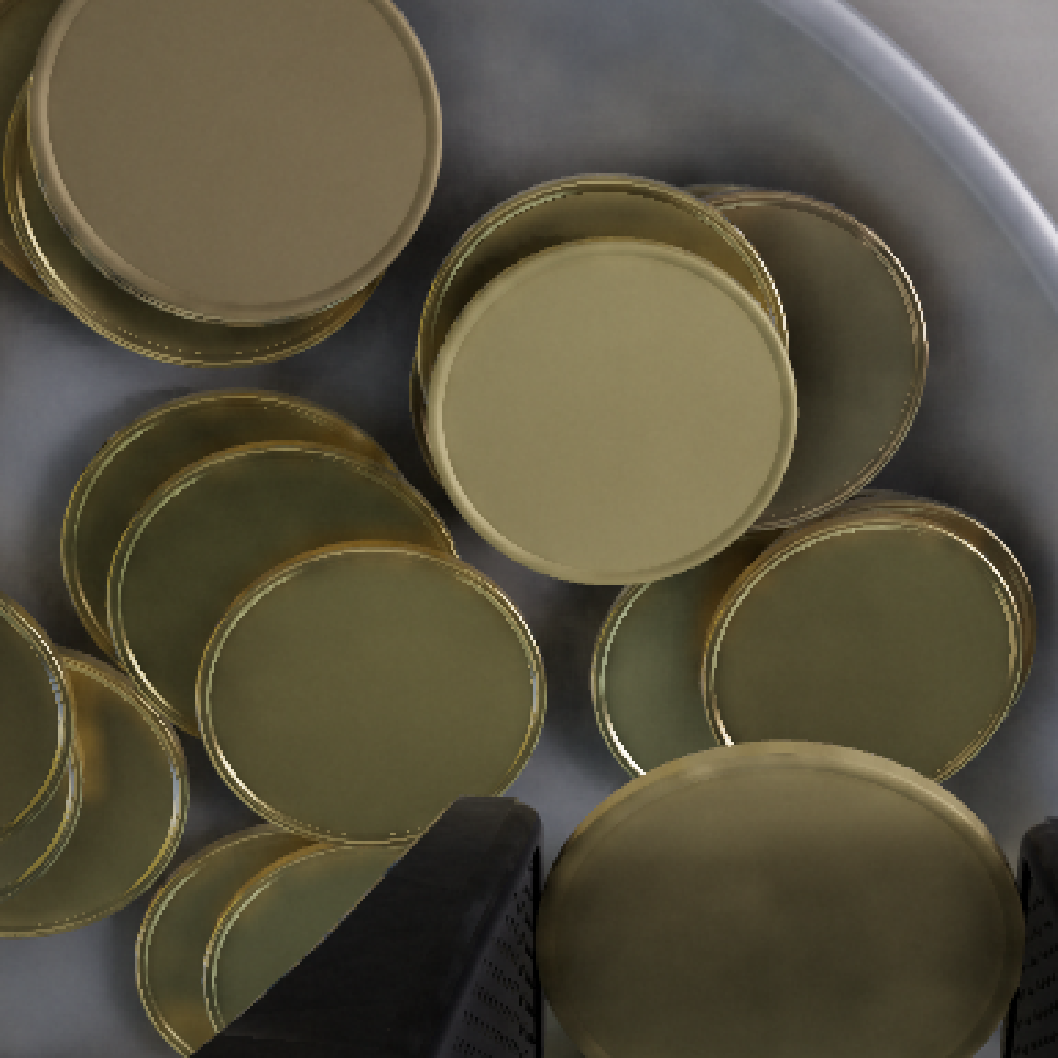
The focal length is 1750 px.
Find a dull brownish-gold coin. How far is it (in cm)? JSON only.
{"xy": [248, 149], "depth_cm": 15.0}
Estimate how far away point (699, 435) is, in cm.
16.2
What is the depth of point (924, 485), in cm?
18.2
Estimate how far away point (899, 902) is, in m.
0.12
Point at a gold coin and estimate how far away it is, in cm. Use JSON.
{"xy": [762, 905], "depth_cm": 11.9}
